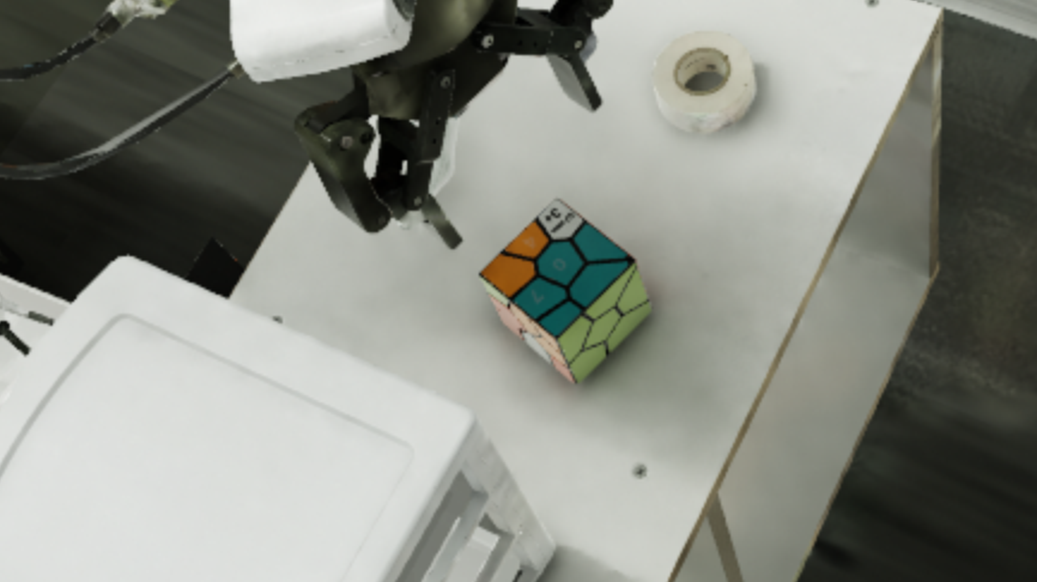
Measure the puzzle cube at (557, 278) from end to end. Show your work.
Real size ≈ 7.7 cm
Edges: (516, 237), (620, 341)
Apparent size = √((620 − 516)² + (341 − 237)²) = 147 px
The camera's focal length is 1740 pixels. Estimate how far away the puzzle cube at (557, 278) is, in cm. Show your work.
Distance from the camera = focal length × real size / apparent size = 1740 × 7.7 / 147 = 91.1 cm
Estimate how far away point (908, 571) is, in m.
1.640
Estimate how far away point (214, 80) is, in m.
0.676
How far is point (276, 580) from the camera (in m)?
0.704
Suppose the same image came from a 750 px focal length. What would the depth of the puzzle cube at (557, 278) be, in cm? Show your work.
Distance from the camera = focal length × real size / apparent size = 750 × 7.7 / 147 = 39.3 cm
